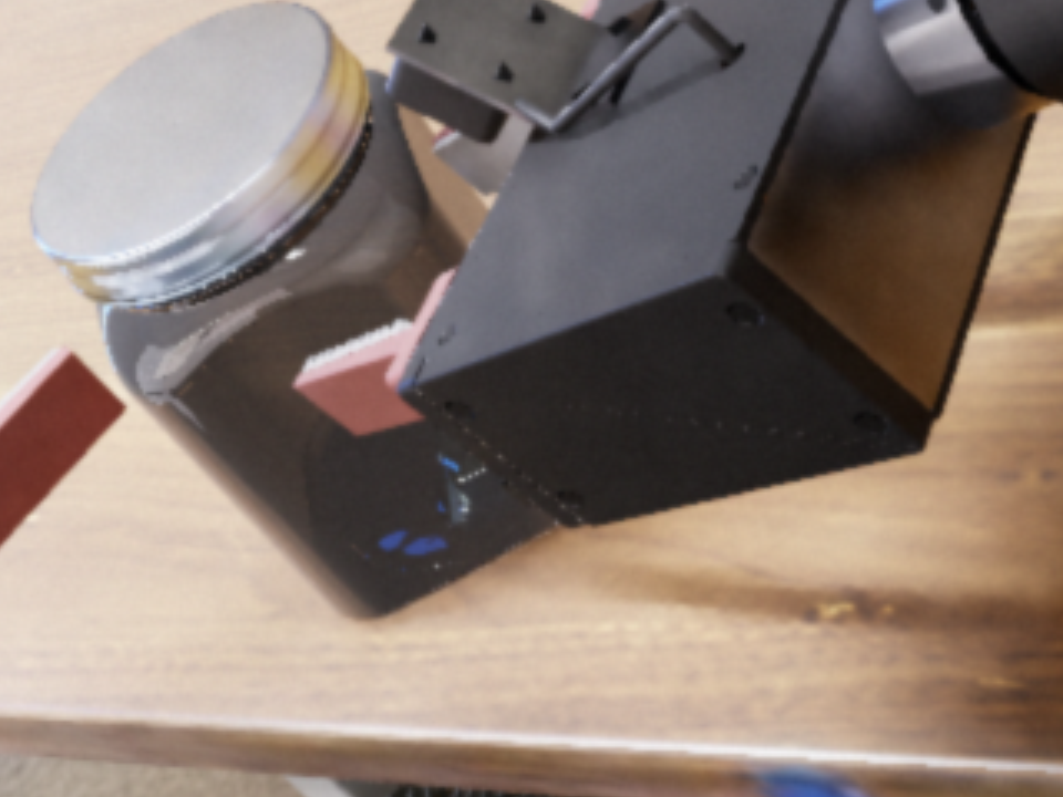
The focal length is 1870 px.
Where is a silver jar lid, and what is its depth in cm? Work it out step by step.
Pixel: (247, 111)
Opposite edges: (63, 270), (339, 40)
Size in the image = √((339 - 63)² + (270 - 40)²) = 359 px
True size ≈ 7.9 cm
Distance = focal length · true size / size in the image = 1870 · 7.9 / 359 = 41.2 cm
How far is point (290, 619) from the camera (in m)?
0.486
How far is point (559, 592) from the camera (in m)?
0.447
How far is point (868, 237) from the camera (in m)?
0.277
